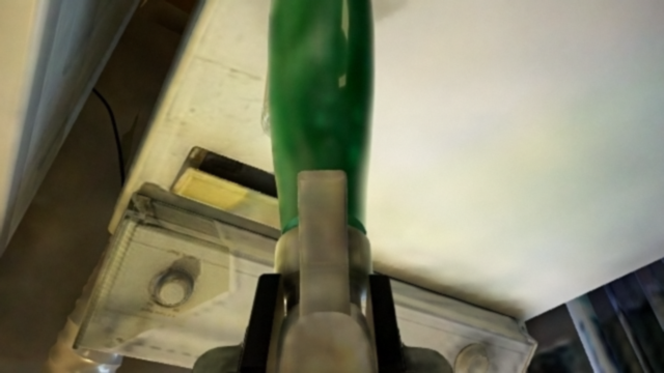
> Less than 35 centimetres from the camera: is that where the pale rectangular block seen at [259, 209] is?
no
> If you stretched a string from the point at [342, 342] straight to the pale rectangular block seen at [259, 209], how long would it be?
50.9 centimetres
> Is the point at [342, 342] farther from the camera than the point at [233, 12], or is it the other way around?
I think the point at [233, 12].
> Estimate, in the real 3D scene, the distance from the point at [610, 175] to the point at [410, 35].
About 33.6 centimetres, straight-line.
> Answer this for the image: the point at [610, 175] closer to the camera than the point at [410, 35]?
no
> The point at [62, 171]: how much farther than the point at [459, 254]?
Roughly 29.3 centimetres farther from the camera.
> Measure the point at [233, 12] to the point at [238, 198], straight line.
I get 23.7 centimetres.
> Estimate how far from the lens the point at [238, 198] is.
Roughly 57.3 centimetres.
